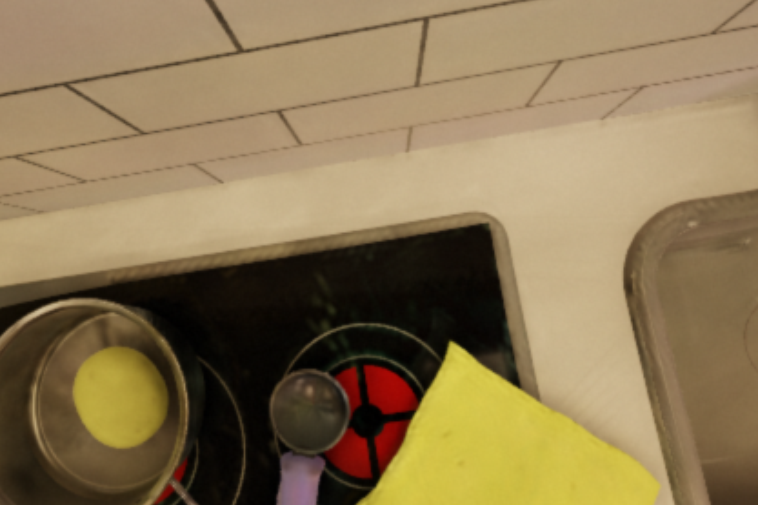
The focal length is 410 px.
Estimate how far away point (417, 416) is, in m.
0.188
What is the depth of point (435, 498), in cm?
18.5
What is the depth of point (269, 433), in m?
0.200
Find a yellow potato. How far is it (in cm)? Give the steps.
Position in the image: (109, 386)
Edges: (92, 355), (148, 438)
Span in pixels = √((148 − 92)² + (438 − 355)²) = 100 px
Actual span ≈ 4.4 cm
Depth = focal length × actual span / span in pixels = 410 × 4.4 / 100 = 18.0 cm
